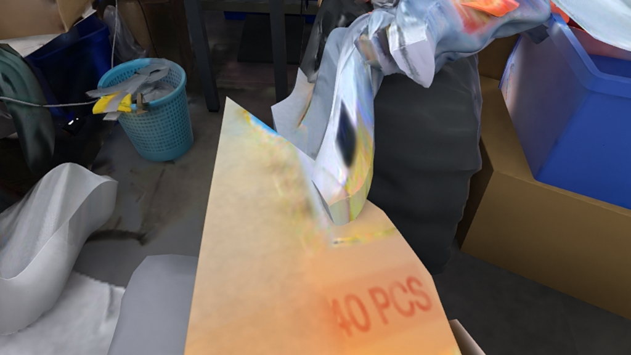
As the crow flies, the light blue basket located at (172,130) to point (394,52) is 3.4 ft.
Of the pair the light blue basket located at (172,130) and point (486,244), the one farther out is the light blue basket located at (172,130).
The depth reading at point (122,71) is 5.1 ft.
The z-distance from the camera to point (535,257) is 4.1 ft.
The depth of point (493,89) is 4.4 ft.
